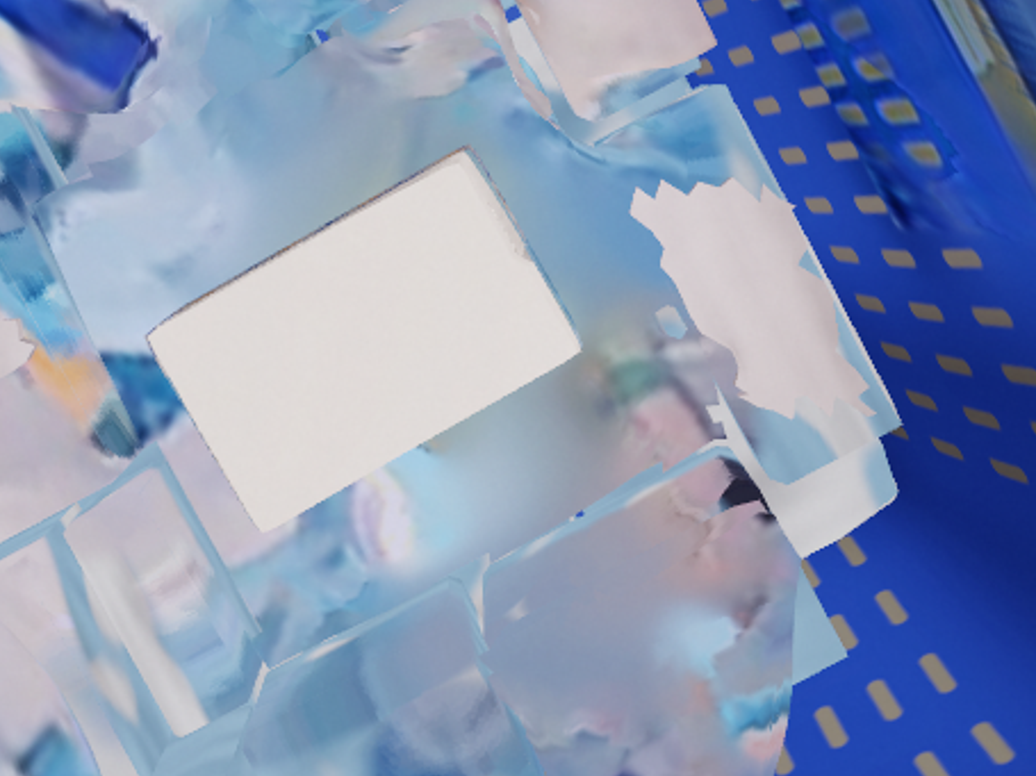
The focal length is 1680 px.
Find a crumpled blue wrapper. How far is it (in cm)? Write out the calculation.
Pixel: (666, 717)
Opposite edges: (546, 772), (792, 649)
Span in pixels = √((792 - 546)² + (772 - 649)²) = 275 px
Real span ≈ 10.0 cm
Distance from the camera = focal length · real span / span in pixels = 1680 · 10.0 / 275 = 61.1 cm
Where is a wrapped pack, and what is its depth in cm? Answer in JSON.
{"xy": [39, 53], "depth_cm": 65.4}
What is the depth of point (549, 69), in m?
0.734
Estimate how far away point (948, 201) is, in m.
0.567
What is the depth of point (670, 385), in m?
0.704
